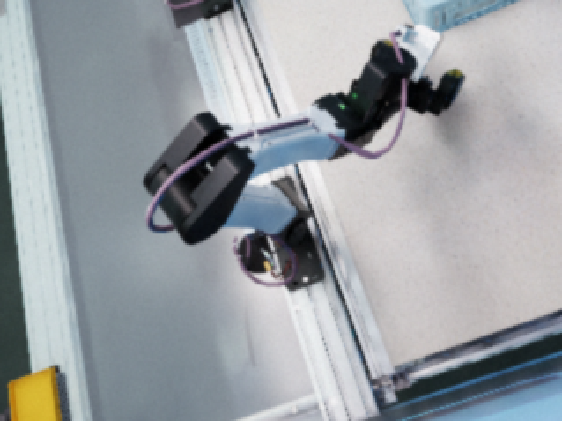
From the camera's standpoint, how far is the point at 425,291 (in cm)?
89.7

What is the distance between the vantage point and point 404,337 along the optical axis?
88.9 centimetres

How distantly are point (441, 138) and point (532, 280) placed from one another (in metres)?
0.28

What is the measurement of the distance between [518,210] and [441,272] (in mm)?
163

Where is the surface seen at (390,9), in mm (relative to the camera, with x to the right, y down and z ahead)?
(218, -400, 1033)

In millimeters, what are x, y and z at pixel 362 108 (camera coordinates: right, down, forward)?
(114, -145, 746)

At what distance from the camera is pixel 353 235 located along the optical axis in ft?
3.11

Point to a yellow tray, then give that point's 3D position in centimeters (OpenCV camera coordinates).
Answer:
(37, 416), at (-41.8, 35.1, 96.7)

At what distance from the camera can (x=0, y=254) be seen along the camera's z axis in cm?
203.0

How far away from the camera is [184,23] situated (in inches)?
45.05

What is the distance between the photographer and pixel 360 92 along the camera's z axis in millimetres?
734

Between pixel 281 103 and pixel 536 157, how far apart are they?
477 mm

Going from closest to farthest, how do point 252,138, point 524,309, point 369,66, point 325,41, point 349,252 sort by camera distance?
point 252,138
point 369,66
point 524,309
point 349,252
point 325,41

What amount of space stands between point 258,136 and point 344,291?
1.411 ft

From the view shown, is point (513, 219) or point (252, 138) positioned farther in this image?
point (513, 219)

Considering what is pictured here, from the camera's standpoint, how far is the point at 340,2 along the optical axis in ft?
3.49

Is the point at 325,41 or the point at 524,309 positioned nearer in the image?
the point at 524,309

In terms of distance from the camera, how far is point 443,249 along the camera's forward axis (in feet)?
2.97
